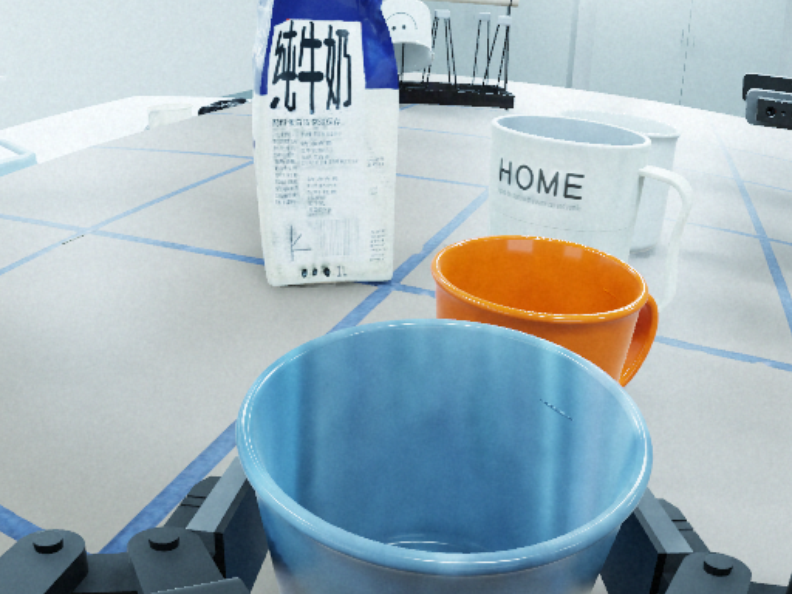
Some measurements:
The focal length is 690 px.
Prompt: how far do I still have to push forward to be even with the white cup located at x=556, y=163
Response: Approximately 18.1 cm.

Prompt: up or down in the cam view to aim at the white cup located at x=556, y=163
Response: Up, as the camera sees it.

Prompt: Do you need to move left to be aligned with the white cup located at x=556, y=163?
Response: No

